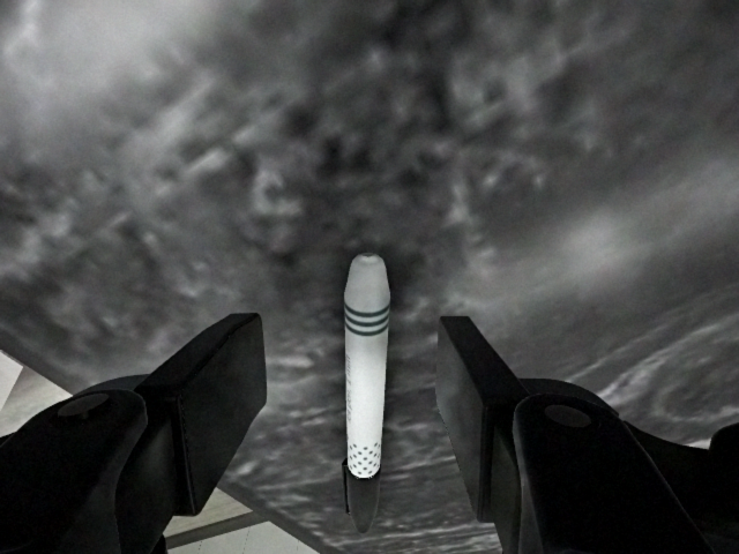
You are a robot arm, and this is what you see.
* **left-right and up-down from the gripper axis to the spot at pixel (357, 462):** Right: 0.0 centimeters / down: 4.9 centimeters.
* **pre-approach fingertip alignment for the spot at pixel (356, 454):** Right: 0.0 centimeters / down: 4.5 centimeters.
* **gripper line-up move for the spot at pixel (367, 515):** Right: 0.4 centimeters / down: 8.4 centimeters.
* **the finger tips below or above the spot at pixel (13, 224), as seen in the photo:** Below.
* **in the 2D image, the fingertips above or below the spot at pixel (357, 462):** Above.
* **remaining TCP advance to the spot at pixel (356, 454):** 1.9 centimeters.
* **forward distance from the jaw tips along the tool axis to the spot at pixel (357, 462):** 2.0 centimeters.
